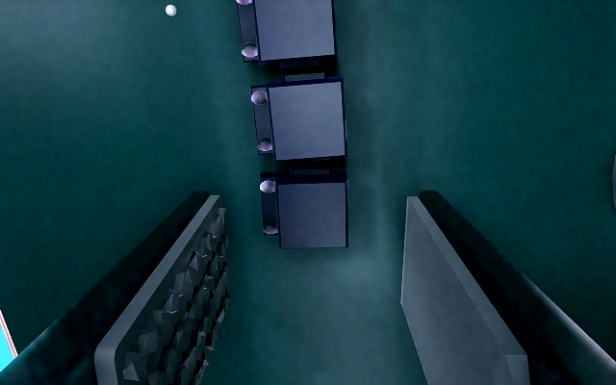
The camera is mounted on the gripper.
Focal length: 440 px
the point at x=75, y=128 sideways correction: 5.3 cm left
the point at x=75, y=128 vertical misalignment, end effector frame: 2.3 cm up
the point at x=471, y=63 left-right relation to gripper: right
the point at x=75, y=128 range from camera: 9.7 cm
gripper translation to the point at x=5, y=45: 6.5 cm left, 4.1 cm up, 1.1 cm forward
the point at x=471, y=63 forward offset from the jaw tips along the tool axis: 1.2 cm
